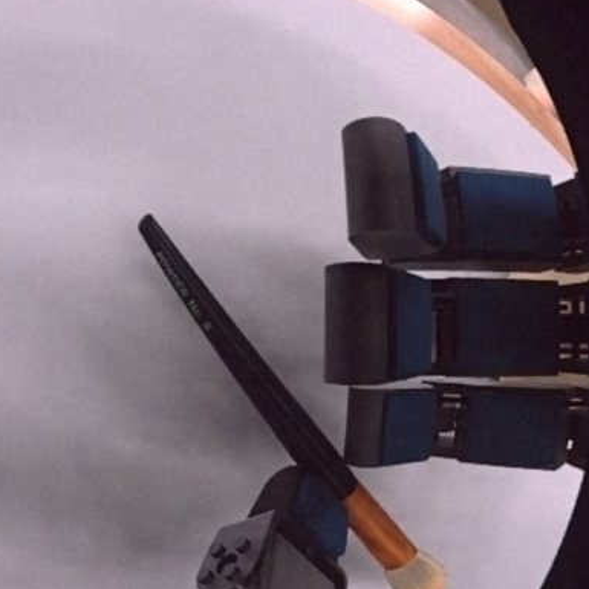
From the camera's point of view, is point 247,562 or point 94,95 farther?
point 94,95

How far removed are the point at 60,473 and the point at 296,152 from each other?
0.162 m

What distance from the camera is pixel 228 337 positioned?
0.098 metres

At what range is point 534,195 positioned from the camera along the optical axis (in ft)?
0.279

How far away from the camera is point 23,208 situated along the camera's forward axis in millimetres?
111

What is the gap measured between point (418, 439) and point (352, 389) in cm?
2.6

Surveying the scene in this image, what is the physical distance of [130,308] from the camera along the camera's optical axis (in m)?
0.123

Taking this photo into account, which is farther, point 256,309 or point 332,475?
point 256,309

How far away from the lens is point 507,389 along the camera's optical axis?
100mm

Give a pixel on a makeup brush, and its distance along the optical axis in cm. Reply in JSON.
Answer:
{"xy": [398, 553], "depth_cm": 10.5}

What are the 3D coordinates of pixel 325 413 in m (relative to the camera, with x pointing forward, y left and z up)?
(0.146, -0.013, -0.049)

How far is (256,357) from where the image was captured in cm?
10.1

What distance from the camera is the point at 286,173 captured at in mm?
154

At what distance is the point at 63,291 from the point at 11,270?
23 millimetres

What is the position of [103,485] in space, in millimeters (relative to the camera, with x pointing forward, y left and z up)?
(109, 69, -68)

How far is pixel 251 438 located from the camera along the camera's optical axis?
133 millimetres

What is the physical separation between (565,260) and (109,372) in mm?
154

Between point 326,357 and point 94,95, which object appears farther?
point 94,95
